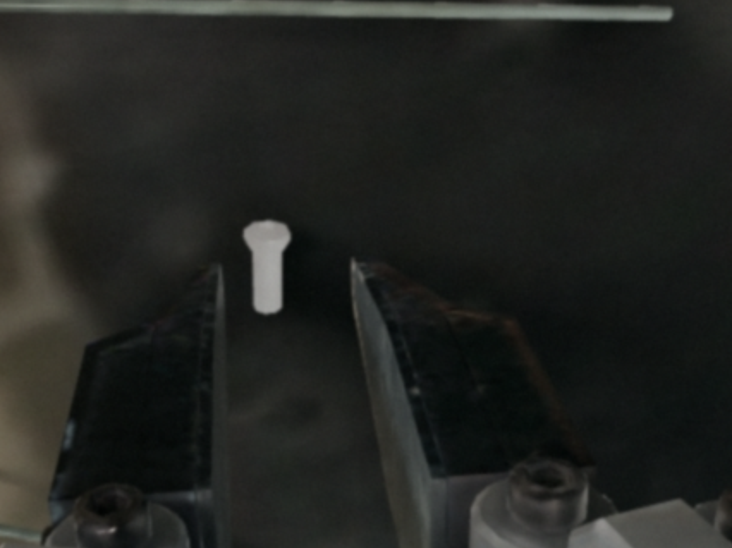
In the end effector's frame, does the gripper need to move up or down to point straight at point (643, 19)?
Up
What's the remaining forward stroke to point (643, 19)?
0.009 meters
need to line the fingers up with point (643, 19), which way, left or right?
Right
